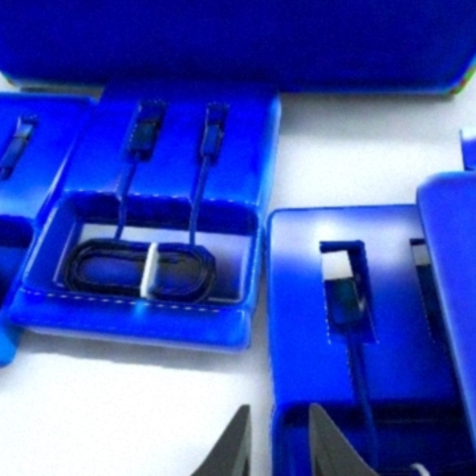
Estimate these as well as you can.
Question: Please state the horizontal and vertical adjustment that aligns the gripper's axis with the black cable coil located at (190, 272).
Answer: left by 0.039 metres, then up by 0.037 metres

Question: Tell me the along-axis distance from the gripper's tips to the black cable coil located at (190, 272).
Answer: 0.044 metres

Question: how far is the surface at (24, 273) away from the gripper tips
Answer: 0.123 metres

